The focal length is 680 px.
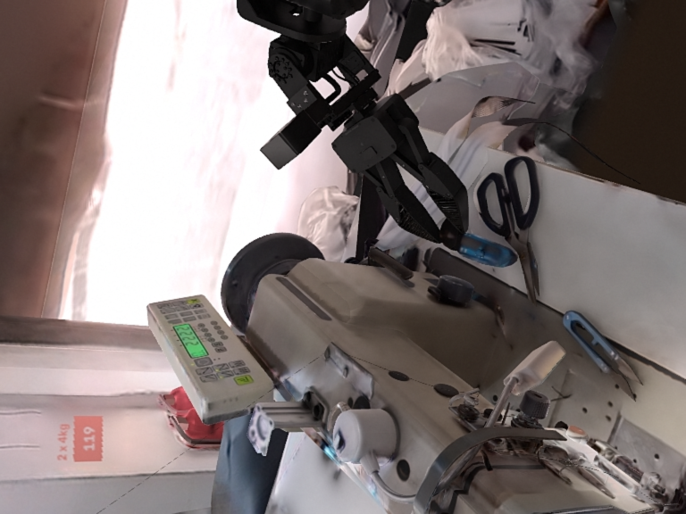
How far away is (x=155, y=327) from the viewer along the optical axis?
754mm

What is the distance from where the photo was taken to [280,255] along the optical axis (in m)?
0.80

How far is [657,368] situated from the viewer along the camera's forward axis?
58.6 centimetres

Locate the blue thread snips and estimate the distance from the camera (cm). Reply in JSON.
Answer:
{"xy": [568, 323], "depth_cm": 66.2}

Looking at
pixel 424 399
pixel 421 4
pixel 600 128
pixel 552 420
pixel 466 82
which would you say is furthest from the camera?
pixel 421 4

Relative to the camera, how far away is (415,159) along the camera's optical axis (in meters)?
0.73

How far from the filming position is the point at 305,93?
685 millimetres

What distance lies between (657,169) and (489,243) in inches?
25.82

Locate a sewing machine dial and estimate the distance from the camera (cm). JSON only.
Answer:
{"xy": [456, 291], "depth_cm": 72.3}

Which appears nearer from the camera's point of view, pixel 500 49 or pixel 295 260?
pixel 295 260

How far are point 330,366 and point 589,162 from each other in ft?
2.38

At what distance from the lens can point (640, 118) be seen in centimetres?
114.7

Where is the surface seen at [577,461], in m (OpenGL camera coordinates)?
(0.173, -0.151, -0.498)

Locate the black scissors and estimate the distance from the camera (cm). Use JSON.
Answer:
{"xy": [528, 263], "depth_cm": 71.8}

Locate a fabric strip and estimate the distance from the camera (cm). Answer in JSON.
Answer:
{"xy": [455, 138], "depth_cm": 85.0}

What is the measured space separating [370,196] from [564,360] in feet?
1.35

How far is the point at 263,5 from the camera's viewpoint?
0.70m

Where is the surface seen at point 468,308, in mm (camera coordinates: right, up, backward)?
(137, -56, -738)

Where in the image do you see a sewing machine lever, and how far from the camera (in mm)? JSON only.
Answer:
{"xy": [394, 265], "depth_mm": 770}

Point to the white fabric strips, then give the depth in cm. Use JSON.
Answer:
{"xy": [488, 134], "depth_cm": 81.4}

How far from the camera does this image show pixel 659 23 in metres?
1.09

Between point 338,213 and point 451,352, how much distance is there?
2.404 feet
